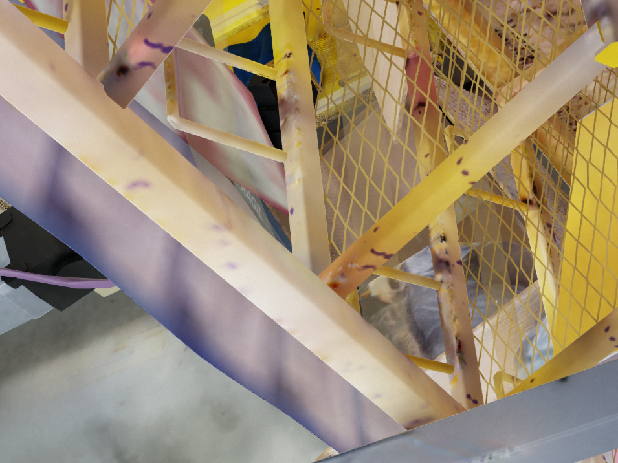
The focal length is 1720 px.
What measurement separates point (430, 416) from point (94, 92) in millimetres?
246

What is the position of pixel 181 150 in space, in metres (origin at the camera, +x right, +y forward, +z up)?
(-0.058, 0.780, 0.037)

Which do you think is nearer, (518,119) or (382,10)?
(518,119)

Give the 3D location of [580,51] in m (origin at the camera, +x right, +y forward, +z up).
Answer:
(0.090, 0.570, 0.059)

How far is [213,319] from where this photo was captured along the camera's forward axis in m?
0.77

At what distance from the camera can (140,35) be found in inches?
21.06

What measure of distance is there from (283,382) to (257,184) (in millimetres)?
101

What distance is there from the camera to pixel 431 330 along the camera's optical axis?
1362 millimetres

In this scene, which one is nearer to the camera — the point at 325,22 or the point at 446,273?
the point at 446,273

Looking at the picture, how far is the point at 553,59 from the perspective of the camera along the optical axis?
594 mm

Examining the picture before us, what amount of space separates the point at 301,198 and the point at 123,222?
0.08 metres

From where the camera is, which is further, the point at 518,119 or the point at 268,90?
the point at 268,90

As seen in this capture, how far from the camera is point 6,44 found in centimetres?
50.6

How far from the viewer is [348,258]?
0.66 metres

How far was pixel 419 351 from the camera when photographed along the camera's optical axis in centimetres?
136.2

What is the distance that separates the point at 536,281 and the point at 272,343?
45.2 cm

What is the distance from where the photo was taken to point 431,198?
0.62 m
